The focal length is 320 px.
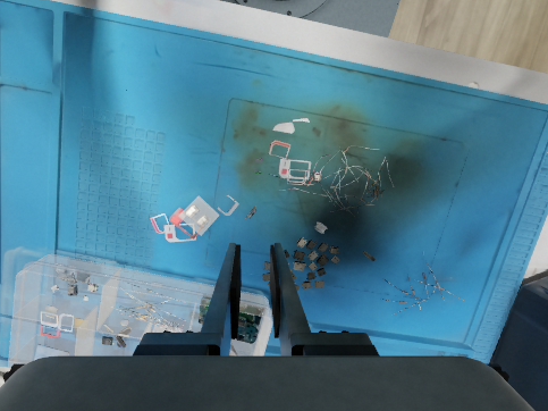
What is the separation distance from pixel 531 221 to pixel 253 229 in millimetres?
238

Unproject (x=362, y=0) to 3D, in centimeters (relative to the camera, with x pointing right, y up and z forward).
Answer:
(17.0, 40.3, 65.9)

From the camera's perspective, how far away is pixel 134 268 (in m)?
0.265

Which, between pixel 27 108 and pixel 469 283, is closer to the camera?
pixel 27 108

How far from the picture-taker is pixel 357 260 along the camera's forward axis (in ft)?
0.938

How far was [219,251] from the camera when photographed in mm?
270

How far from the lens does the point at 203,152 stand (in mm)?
252

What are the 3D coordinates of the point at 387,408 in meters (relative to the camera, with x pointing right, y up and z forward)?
(0.027, -0.049, 0.079)

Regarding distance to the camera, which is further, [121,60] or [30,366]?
[121,60]

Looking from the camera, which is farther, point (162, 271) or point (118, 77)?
point (162, 271)

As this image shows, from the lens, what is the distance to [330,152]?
0.264 meters

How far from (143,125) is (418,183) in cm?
22.6

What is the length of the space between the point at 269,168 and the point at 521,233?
0.742ft

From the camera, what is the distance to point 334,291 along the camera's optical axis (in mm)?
289

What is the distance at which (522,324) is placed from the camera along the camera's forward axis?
289 millimetres

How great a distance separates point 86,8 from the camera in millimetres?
219

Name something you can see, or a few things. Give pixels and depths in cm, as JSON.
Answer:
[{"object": "translucent square packet", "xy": [201, 210], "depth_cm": 25.3}, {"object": "blue silicone mat", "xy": [90, 142], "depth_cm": 24.0}]

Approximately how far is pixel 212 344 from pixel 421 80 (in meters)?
0.245
